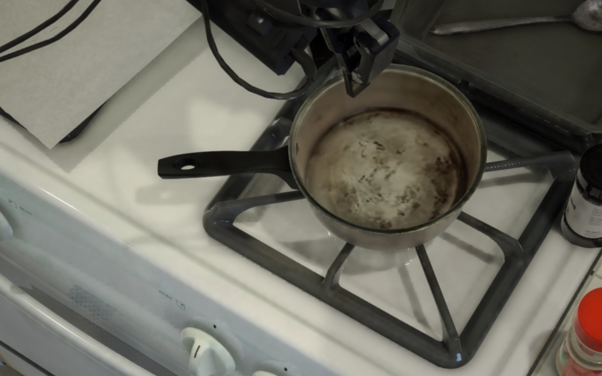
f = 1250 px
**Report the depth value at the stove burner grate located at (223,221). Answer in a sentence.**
In this image, the depth of the stove burner grate located at (223,221) is roughly 42.8 inches.

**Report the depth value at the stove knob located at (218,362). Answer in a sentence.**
In this image, the depth of the stove knob located at (218,362) is roughly 43.4 inches.

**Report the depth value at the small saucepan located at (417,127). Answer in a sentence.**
In this image, the depth of the small saucepan located at (417,127) is roughly 43.2 inches.

